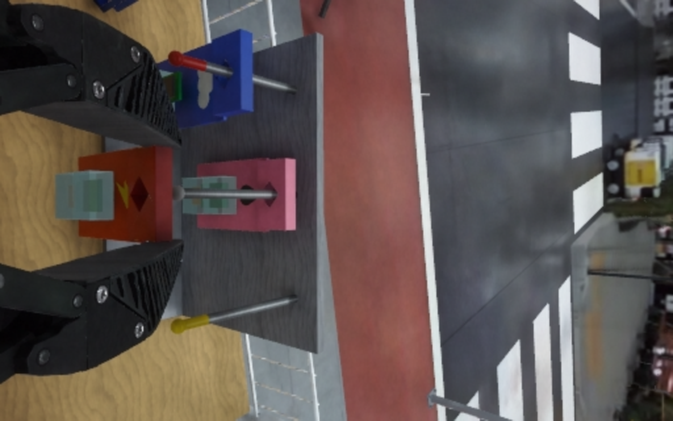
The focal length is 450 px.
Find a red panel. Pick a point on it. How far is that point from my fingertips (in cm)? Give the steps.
Where the fingertips would meet: at (174, 194), depth ≈ 20.0 cm
Red panel: at (125, 204), depth ≈ 21.4 cm
Ahead = object depth - fingertip depth = 21.4 - 20.0 = 1.4 cm
Right of the fingertips ≈ -2.8 cm
Down from the fingertips ≈ 0.4 cm
Total distance = √(ahead² + right² + down²) = √(1.4² + (-2.8)² + 0.4²) = 3.2 cm
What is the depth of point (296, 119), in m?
0.266
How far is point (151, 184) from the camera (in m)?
0.187
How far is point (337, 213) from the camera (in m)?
1.978
